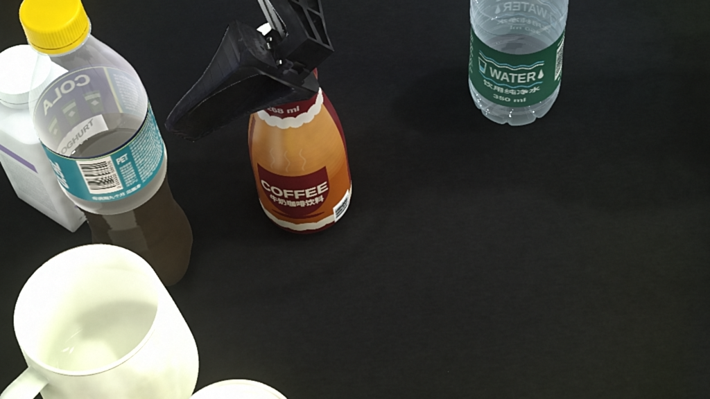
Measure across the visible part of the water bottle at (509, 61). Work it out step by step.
True span ≈ 5.9 cm
Edge pixels: (469, 61), (561, 63)
Span in the image = √((561 − 469)² + (63 − 61)²) = 92 px
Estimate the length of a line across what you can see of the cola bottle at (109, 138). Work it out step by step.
True span ≈ 6.0 cm
Edge pixels: (49, 160), (155, 122)
Span in the image = √((155 − 49)² + (160 − 122)²) = 113 px
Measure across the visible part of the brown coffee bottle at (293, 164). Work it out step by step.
True span ≈ 5.9 cm
Edge pixels: (253, 173), (347, 153)
Span in the image = √((347 − 253)² + (173 − 153)²) = 96 px
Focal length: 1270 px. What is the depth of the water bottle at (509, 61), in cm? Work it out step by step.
Depth = focal length × true span / span in the image = 1270 × 5.9 / 92 = 81.4 cm
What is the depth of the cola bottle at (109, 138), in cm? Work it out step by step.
Depth = focal length × true span / span in the image = 1270 × 6.0 / 113 = 67.4 cm
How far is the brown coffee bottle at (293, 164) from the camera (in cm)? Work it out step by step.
Depth = focal length × true span / span in the image = 1270 × 5.9 / 96 = 78.1 cm
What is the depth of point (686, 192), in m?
0.82
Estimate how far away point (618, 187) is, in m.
0.83
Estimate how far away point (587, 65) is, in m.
0.88
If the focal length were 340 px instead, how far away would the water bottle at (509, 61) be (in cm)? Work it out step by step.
Depth = focal length × true span / span in the image = 340 × 5.9 / 92 = 21.8 cm
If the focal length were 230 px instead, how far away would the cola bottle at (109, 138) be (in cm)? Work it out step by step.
Depth = focal length × true span / span in the image = 230 × 6.0 / 113 = 12.2 cm
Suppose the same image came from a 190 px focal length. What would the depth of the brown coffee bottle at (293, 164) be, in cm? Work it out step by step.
Depth = focal length × true span / span in the image = 190 × 5.9 / 96 = 11.7 cm
